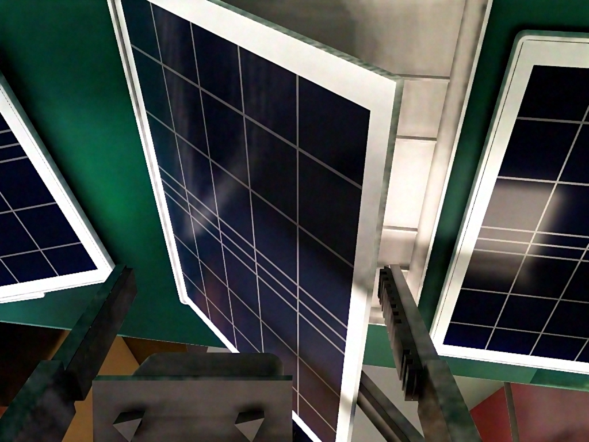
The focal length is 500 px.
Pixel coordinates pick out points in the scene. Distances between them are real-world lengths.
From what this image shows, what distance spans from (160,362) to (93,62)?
21.1cm

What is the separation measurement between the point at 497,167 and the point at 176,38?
16.0 centimetres

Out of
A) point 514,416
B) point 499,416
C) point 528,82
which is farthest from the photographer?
point 499,416

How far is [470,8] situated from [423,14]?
1.9 centimetres

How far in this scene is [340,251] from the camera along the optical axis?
167 millimetres

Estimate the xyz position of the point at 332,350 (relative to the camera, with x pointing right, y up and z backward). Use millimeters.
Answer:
(16, -53, -205)

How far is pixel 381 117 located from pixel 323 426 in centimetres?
18.1

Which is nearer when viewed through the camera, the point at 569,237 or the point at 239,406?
the point at 239,406

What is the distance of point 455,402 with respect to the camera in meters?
0.122

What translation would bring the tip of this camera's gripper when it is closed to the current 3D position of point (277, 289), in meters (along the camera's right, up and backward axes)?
(0.006, -0.008, -0.032)

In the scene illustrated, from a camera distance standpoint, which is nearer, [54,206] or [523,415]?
[54,206]

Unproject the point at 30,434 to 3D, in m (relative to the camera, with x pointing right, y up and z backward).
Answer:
(-0.063, -0.051, -0.118)

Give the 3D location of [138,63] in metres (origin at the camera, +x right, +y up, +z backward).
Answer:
(-0.071, 0.072, -0.227)

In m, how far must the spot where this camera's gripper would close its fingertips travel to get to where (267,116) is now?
0.061

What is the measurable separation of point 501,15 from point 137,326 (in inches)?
12.93

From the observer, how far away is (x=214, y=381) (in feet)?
0.220

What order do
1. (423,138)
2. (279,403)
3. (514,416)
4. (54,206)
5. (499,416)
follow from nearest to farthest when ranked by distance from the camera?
(279,403) → (423,138) → (54,206) → (514,416) → (499,416)

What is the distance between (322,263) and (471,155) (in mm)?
118

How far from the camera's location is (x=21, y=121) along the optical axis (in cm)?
26.5

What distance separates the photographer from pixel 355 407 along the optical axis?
0.718 feet

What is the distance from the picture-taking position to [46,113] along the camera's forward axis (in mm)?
271

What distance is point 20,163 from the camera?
28.1 centimetres

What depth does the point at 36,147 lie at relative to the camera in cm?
27.5

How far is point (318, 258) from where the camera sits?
0.592 feet

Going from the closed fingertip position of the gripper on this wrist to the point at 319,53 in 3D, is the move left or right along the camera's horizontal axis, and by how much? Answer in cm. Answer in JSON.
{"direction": "right", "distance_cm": 2.0}

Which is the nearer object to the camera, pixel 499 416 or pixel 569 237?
pixel 569 237

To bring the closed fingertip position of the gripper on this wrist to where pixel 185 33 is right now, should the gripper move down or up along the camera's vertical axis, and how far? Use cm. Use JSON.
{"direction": "up", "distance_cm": 9.1}
